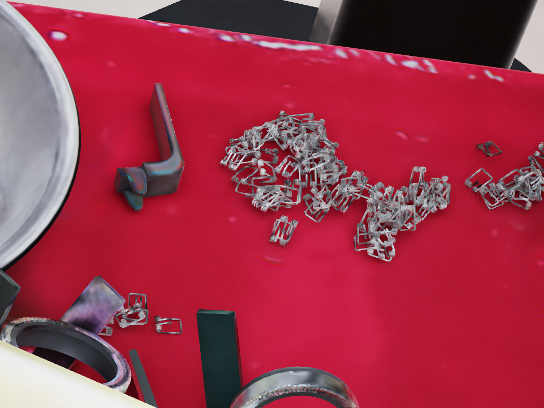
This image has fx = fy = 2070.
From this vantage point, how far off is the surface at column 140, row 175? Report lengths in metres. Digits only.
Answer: 1.16
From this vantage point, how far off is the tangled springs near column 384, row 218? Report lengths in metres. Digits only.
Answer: 1.19
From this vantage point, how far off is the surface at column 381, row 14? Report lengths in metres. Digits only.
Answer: 1.57
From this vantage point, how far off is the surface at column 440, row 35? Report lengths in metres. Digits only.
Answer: 1.58
